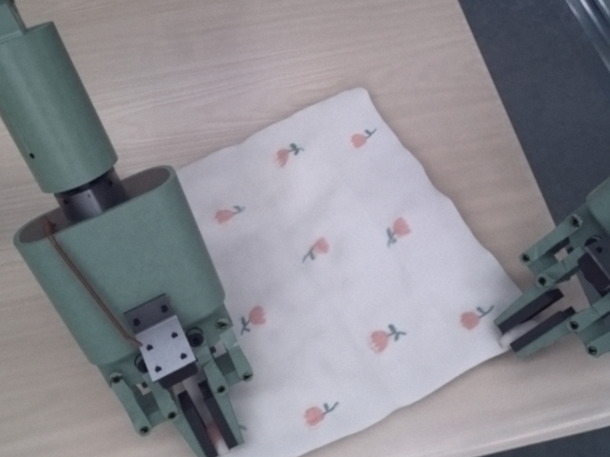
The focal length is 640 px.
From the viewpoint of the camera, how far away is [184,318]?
0.400m

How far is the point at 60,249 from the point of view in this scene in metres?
0.349

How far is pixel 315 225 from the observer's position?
0.551 meters

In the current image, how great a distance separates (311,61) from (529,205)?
0.254 meters

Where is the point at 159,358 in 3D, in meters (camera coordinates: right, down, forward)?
(-0.086, 0.077, 0.376)

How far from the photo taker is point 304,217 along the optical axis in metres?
0.558

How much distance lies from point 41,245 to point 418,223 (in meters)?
0.305

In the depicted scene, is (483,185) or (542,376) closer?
(542,376)

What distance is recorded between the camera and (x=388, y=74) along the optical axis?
0.634 m

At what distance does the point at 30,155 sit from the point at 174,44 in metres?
0.350

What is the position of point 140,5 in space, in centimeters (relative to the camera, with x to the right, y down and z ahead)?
(-17.7, -24.0, 67.3)

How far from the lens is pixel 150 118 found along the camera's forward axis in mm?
612

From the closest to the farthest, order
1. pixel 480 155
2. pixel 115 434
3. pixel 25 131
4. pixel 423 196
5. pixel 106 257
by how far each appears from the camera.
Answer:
pixel 25 131 < pixel 106 257 < pixel 115 434 < pixel 423 196 < pixel 480 155

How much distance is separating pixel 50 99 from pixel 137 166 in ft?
0.881

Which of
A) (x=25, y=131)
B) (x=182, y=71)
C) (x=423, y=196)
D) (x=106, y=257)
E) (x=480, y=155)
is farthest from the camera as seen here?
(x=182, y=71)

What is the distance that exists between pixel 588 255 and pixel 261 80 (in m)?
0.363

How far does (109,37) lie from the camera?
655 mm

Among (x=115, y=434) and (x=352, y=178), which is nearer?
(x=115, y=434)

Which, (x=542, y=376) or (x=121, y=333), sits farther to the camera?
(x=542, y=376)

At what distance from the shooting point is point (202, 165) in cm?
58.4

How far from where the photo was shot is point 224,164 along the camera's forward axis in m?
0.584

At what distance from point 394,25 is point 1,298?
0.461 meters

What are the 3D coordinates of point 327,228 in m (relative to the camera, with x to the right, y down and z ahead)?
(0.020, 0.000, 0.548)
